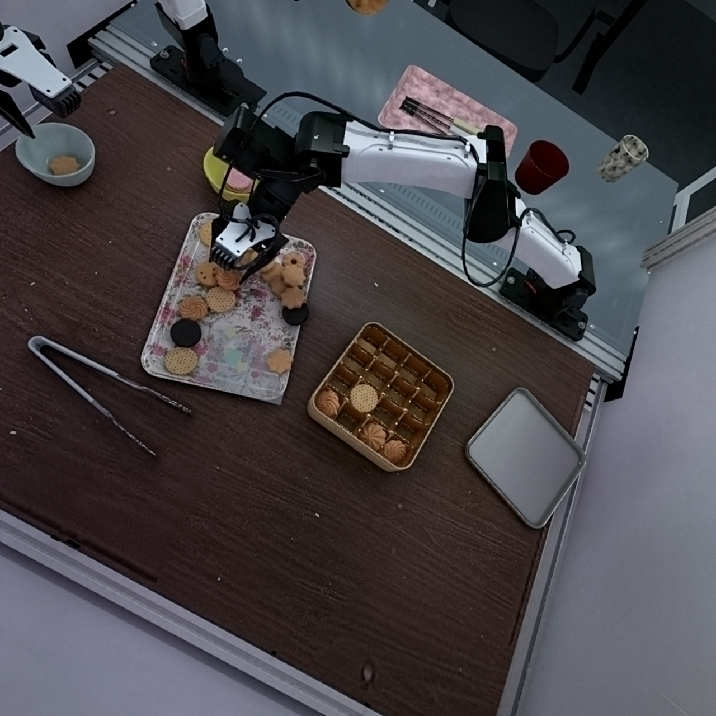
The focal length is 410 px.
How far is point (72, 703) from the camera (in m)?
0.335
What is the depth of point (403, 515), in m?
0.649
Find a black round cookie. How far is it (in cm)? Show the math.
Pixel: (181, 337)
Edge pixels: (170, 333), (201, 333)
Apparent span = 201 - 170 = 31 px
Actual span ≈ 4.6 cm
Depth = focal length · actual span / apparent span = 410 · 4.6 / 31 = 60.8 cm
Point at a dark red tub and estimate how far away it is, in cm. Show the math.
Pixel: (552, 165)
Edge pixels: (527, 150), (552, 185)
Apparent span = √((552 - 527)² + (185 - 150)²) = 43 px
Actual span ≈ 9.4 cm
Depth = focal length · actual span / apparent span = 410 · 9.4 / 43 = 89.6 cm
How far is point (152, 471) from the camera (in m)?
0.576
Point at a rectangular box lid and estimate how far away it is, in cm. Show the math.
Pixel: (528, 461)
Edge pixels: (489, 416), (563, 496)
Apparent span = √((563 - 489)² + (496 - 416)²) = 109 px
Actual span ≈ 19.1 cm
Depth = focal length · actual span / apparent span = 410 · 19.1 / 109 = 71.8 cm
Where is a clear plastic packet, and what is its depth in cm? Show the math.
Pixel: (221, 360)
Edge pixels: (215, 387), (238, 332)
Apparent span = √((238 - 215)² + (387 - 332)²) = 60 px
Actual span ≈ 9.9 cm
Depth = focal length · actual span / apparent span = 410 · 9.9 / 60 = 67.7 cm
